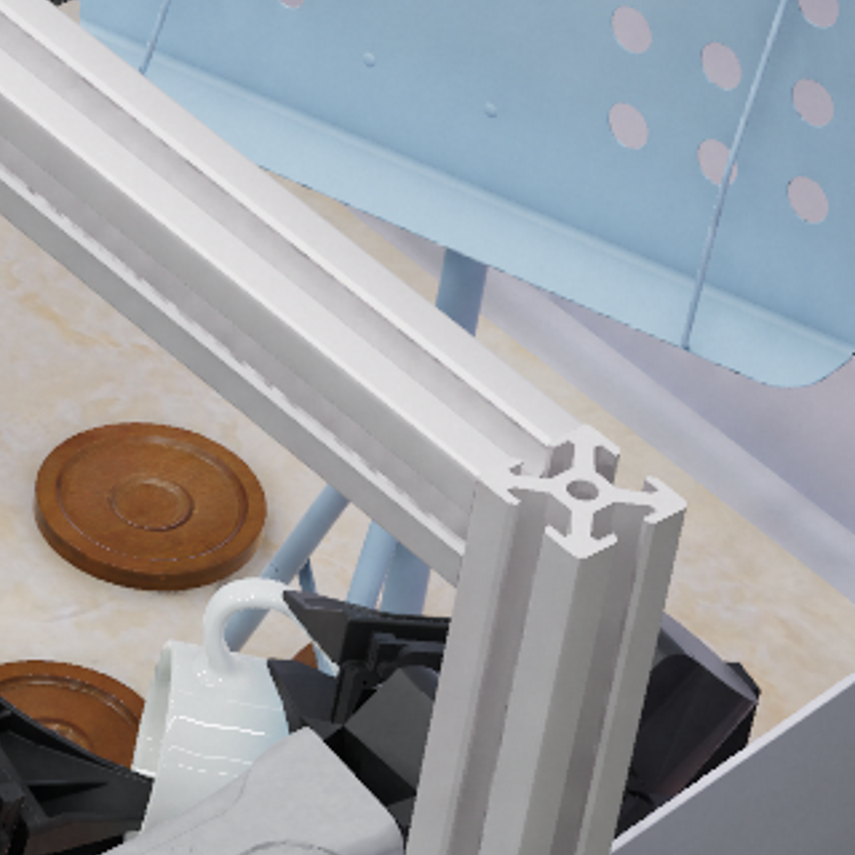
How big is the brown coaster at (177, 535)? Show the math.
Real size ~ 11.2 cm
Edges: (32, 506), (266, 506)
Size in the image = 266 - 32 = 234 px
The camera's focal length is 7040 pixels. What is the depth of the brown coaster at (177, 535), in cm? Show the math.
Distance = focal length * real size / size in the image = 7040 * 11.2 / 234 = 337.0 cm
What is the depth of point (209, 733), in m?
2.819
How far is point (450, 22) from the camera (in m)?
2.774
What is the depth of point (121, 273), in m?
1.918
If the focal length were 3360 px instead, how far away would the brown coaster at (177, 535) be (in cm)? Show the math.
Distance = focal length * real size / size in the image = 3360 * 11.2 / 234 = 160.8 cm
